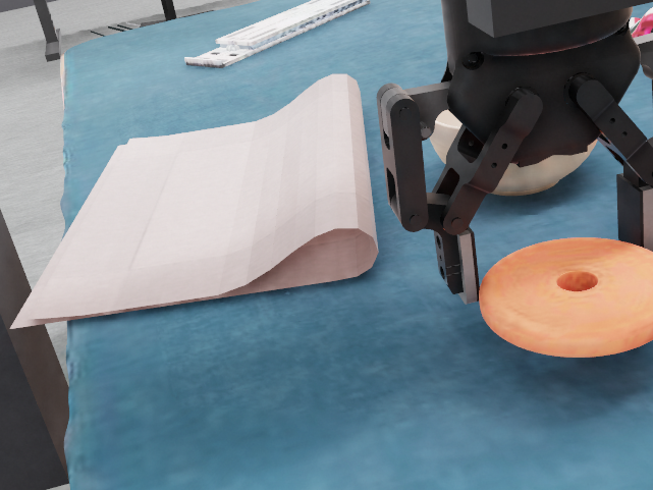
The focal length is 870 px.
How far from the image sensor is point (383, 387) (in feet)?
1.30

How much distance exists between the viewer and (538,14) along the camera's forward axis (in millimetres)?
272

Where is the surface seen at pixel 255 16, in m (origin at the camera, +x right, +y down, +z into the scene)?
(-0.095, -0.303, 1.160)

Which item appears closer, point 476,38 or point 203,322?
point 476,38

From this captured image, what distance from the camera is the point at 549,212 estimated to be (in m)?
0.52

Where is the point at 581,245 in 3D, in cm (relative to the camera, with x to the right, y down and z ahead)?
(12.0, 0.0, 40.5)

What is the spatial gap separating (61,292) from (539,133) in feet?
1.00

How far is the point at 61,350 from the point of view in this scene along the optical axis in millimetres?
1857

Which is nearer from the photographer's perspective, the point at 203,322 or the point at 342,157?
the point at 203,322

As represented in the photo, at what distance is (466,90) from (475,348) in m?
0.13

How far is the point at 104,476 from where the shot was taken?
1.231 feet

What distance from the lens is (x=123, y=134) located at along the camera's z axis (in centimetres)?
79.9

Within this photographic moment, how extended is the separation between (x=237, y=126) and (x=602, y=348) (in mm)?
472

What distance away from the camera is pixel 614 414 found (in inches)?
13.95

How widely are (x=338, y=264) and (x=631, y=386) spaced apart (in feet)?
0.62

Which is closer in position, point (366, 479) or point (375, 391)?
point (366, 479)

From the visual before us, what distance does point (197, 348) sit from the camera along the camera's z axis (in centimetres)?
45.4
